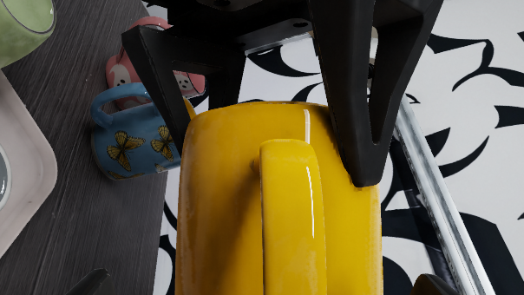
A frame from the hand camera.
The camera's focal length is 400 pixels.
Q1. Determine if the end effector, advanced 100mm along its pointing direction, would still be short of the spot at (31, 110). Reply YES or NO.
A1. YES.

Q2. Horizontal and vertical move so the jaws point at the spot at (193, 43) in mm? Just the number. Count right and down as positive.
A2. [-30, -29]

Q3. Say whether the arm needs to shift left or right to align with the spot at (31, 110).
A3. left

Q4. I need the approach-axis distance from the fingertips to the spot at (193, 43). Give it in mm. Just the number.
A4. 124

